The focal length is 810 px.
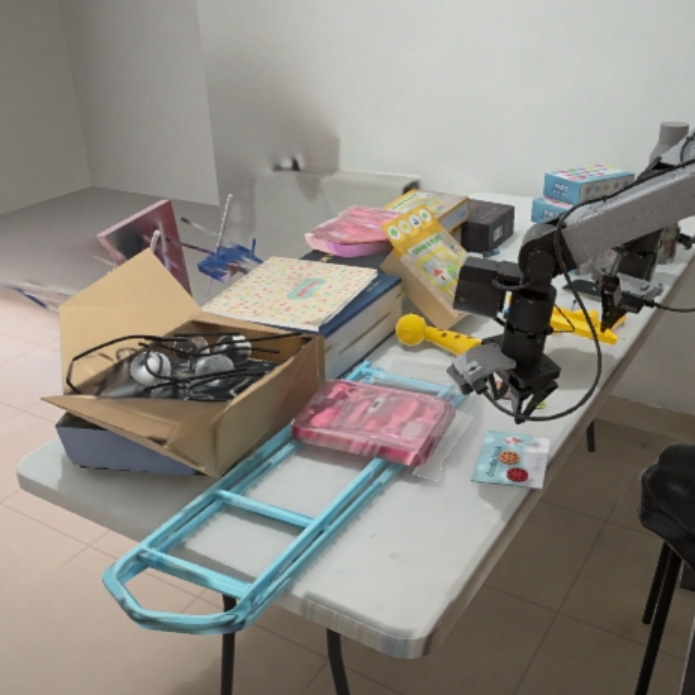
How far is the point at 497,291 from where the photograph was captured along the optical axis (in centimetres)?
103.3

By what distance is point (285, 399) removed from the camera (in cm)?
123.5

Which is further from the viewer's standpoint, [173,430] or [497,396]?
[497,396]

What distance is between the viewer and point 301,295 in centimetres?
146.7

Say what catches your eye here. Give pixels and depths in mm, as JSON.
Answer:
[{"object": "product box", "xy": [441, 256], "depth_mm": 1611}, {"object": "light blue packet", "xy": [503, 441], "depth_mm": 1214}, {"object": "sketch book", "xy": [322, 294], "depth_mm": 1469}, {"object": "pink kit case", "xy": [430, 465], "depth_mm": 1141}]

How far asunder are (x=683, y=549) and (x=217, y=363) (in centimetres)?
81.5

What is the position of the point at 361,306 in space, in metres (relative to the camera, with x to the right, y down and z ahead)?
(0.025, -0.074, 1.437)

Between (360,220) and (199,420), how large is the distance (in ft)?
2.745

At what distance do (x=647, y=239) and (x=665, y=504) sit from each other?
45.7cm

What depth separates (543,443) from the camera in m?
1.206

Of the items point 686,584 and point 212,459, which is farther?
point 686,584

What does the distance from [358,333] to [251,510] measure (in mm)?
469

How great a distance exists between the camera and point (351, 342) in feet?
4.671

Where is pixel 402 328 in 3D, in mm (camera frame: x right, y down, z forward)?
(102, -35, 1499)

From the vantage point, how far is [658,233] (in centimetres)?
133.3

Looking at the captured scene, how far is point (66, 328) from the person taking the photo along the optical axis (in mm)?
1188

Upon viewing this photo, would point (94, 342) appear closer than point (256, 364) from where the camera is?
Yes

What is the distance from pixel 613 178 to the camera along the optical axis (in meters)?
1.753
